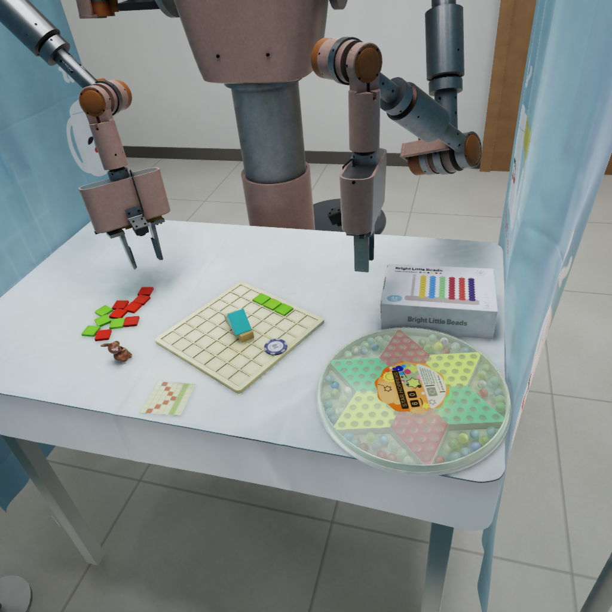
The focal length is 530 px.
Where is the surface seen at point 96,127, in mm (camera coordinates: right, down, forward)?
(-360, -307, 903)

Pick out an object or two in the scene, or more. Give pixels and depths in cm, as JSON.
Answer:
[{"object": "grid board", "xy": [199, 329], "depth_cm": 95.4}, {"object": "white bead toy box", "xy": [449, 309], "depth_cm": 86.1}, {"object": "pattern card", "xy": [159, 398], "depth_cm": 83.5}]

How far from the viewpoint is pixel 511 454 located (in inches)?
61.43

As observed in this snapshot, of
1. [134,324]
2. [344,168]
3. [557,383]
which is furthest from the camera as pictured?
[557,383]

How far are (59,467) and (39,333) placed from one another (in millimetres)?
849

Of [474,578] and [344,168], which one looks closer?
[344,168]

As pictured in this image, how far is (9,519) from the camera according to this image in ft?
5.00

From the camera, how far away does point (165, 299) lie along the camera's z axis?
3.453 feet

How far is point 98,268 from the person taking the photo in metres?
1.17

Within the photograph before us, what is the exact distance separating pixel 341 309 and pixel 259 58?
546 mm

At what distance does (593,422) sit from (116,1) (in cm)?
173.8

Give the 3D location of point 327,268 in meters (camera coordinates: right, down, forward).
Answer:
(0.045, -0.079, 1.094)

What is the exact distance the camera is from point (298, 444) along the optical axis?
0.74 meters

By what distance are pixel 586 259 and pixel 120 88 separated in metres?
2.10

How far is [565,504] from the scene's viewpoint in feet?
4.67

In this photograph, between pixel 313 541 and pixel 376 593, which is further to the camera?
pixel 313 541

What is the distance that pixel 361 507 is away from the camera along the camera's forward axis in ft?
4.80

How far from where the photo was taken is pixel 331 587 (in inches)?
51.19
